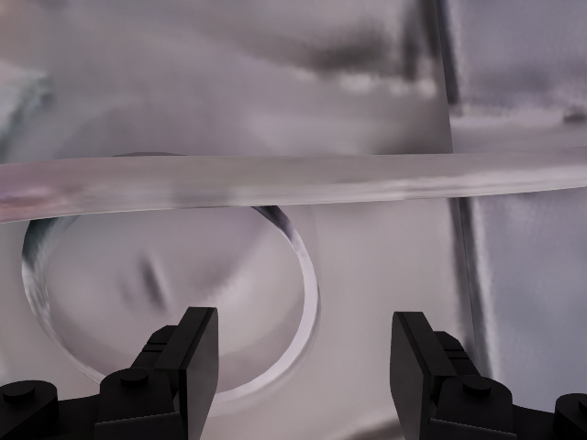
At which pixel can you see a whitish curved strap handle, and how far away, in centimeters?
[77, 178], 14.8 centimeters

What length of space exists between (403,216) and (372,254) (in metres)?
0.014

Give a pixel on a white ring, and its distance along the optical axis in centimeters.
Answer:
(274, 376), 18.2 centimeters

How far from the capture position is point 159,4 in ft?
0.551

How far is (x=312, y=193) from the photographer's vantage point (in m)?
0.152

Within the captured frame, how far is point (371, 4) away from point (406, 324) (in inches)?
3.43

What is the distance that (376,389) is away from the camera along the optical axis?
191mm

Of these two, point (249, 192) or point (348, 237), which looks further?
point (348, 237)

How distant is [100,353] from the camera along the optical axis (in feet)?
0.619

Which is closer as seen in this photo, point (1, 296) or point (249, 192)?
point (249, 192)

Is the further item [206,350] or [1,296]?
[1,296]

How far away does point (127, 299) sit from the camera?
0.607 feet

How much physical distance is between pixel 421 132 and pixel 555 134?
1.43 inches

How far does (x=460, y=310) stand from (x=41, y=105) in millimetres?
138

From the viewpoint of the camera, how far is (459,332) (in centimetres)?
18.6

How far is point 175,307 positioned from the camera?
18.6 centimetres

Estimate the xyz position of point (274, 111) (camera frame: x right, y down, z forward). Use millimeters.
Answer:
(-5, -31, 171)

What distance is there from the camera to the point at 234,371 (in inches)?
7.49

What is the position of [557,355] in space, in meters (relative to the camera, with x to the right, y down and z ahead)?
(0.078, 0.040, 0.180)
